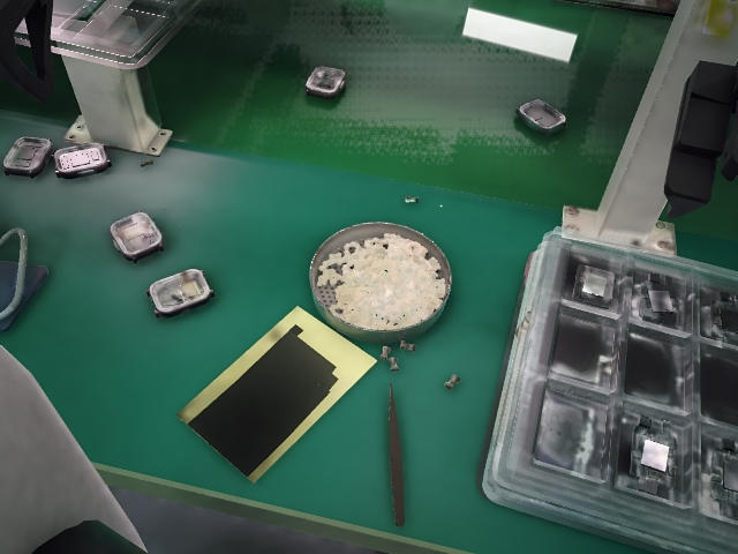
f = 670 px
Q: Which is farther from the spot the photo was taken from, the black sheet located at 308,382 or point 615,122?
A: point 615,122
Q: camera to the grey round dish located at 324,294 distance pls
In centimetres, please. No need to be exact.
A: 56
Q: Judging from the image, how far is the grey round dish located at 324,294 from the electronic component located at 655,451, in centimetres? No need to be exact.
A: 27
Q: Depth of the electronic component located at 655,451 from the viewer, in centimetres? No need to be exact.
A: 44
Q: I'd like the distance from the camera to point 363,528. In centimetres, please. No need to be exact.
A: 44
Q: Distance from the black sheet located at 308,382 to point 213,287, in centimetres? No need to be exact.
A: 12
